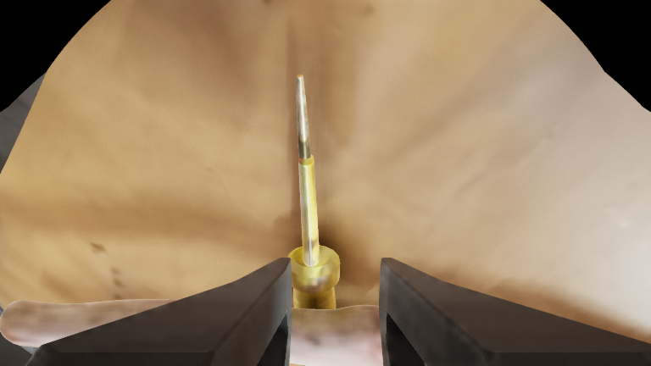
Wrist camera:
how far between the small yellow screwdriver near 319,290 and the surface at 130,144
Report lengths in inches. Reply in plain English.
I get 2.8 in.

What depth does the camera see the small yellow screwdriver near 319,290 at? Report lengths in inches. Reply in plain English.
Roughly 6.5 in.

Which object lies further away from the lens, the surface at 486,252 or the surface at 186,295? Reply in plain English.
That's the surface at 186,295.

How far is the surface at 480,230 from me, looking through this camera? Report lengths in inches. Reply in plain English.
The surface at 480,230 sits about 6.0 in away.

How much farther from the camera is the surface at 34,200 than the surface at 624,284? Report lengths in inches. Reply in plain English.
The surface at 34,200 is 1.9 in farther back.

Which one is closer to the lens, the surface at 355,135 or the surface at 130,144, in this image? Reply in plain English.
Pretty sure it's the surface at 355,135.

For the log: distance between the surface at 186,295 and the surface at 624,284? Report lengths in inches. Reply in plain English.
Around 5.6 in, point to point.

